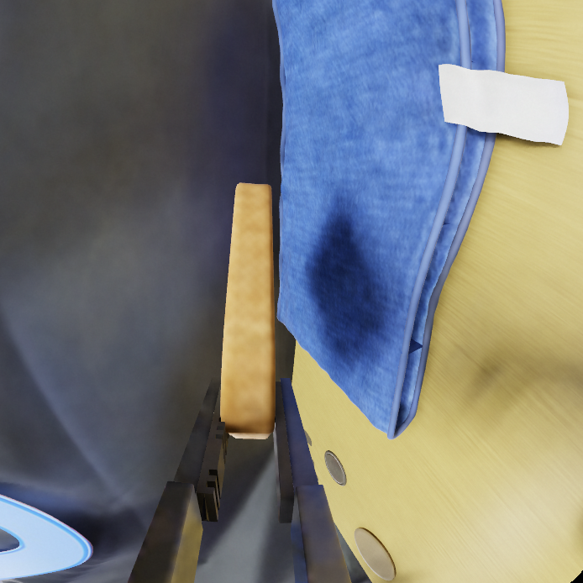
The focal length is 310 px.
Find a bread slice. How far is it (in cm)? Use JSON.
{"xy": [251, 396], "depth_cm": 8.4}
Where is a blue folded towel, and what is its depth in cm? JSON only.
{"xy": [382, 261], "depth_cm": 18.2}
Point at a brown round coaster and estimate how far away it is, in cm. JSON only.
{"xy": [365, 543], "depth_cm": 28.2}
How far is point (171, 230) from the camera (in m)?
0.278
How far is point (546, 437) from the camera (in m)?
0.095
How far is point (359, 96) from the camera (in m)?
0.166
